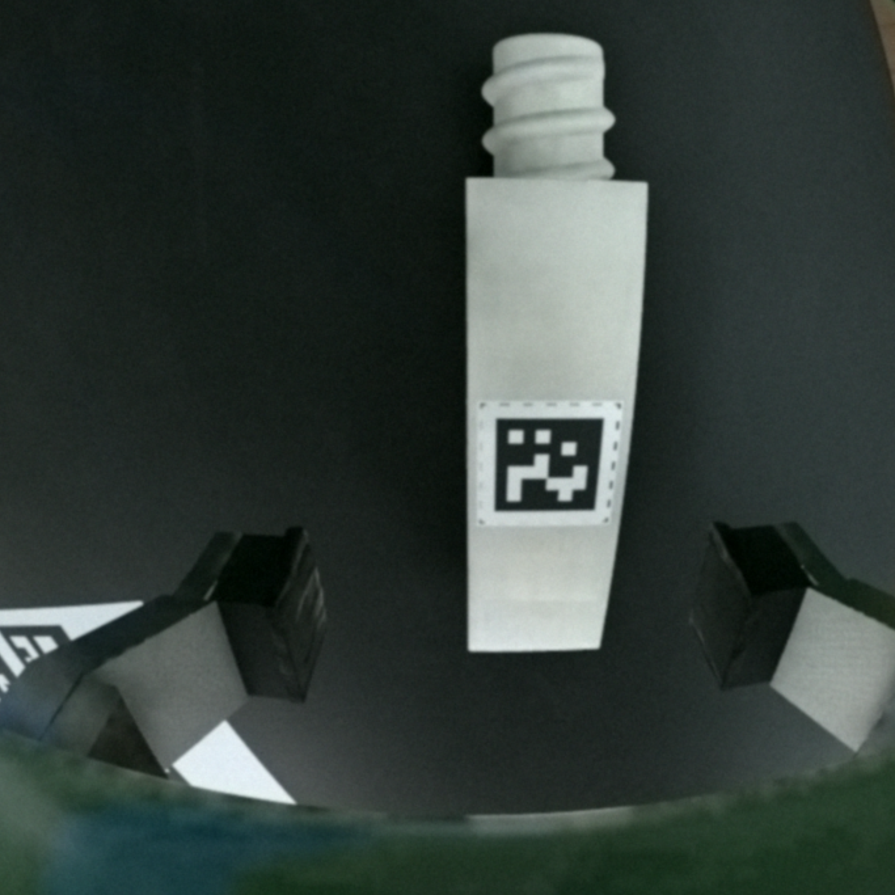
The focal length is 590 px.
Prompt: Tell me how much farther the gripper must advance to line up with the white desk leg seen at (543, 537). Give it in inches. Round it.
Response: 1 inch

Prompt: Tell me how much farther the gripper must advance to line up with the spot at (509, 435). Give it in inches. Round it.
Response: 1 inch

Prompt: What lateral and vertical jog brings the TCP onto the line toward the spot at (481, 764) (inches)? Round it.
Response: Left: 0 inches, down: 5 inches

Prompt: If the gripper were to line up with the spot at (38, 434), would it shift left or right?
Response: Left

Prompt: Is the white desk leg seen at (543, 537) within 1.1 inches of the gripper's line of approach? Return a boolean.
Response: True

Prompt: Quick one: depth of the spot at (38, 434) (inches)? Round it.
Response: 6 inches

